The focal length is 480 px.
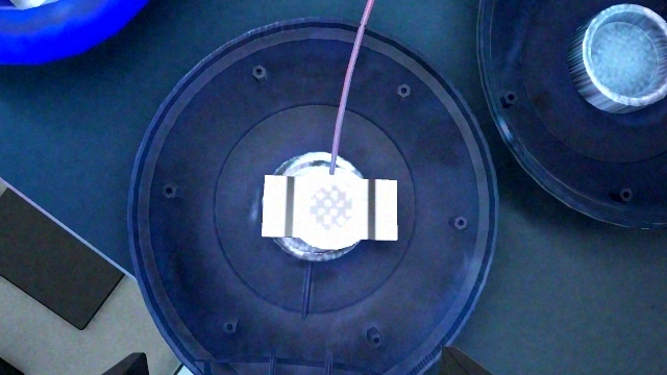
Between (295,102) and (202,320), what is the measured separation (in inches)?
2.82

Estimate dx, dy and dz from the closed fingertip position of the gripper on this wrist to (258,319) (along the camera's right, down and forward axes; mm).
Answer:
(-14, -2, 36)

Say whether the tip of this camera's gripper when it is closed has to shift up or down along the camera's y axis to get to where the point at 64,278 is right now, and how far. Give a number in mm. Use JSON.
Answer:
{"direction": "down", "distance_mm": 84}

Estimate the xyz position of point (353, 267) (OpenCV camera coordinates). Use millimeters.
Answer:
(7, 25, 153)

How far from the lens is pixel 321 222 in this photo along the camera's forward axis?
14.0 centimetres

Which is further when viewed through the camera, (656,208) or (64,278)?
(64,278)

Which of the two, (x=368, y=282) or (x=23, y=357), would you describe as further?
(x=23, y=357)

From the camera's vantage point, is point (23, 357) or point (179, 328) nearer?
point (179, 328)

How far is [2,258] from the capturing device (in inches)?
25.86

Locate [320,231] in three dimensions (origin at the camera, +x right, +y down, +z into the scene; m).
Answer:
(-0.004, 0.013, 0.140)

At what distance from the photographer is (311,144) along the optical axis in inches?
6.00

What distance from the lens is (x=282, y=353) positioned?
0.146 metres

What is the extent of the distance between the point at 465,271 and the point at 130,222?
9.6 cm

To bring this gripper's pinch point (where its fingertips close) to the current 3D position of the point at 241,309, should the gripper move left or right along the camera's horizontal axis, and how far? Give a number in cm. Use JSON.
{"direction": "left", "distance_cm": 2.0}

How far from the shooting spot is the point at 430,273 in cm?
15.0

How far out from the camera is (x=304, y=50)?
5.61 inches

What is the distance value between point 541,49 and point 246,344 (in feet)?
0.432

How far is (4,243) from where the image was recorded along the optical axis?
2.156ft

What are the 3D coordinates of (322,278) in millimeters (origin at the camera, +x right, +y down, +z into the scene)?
(-3, 29, 152)

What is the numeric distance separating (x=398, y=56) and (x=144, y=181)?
0.081 metres

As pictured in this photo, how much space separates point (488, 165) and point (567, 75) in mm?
46

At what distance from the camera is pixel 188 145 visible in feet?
0.471

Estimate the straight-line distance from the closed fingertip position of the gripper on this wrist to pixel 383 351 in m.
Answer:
0.041

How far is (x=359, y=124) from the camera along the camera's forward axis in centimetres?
15.3

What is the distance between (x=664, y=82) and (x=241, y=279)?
0.147 m
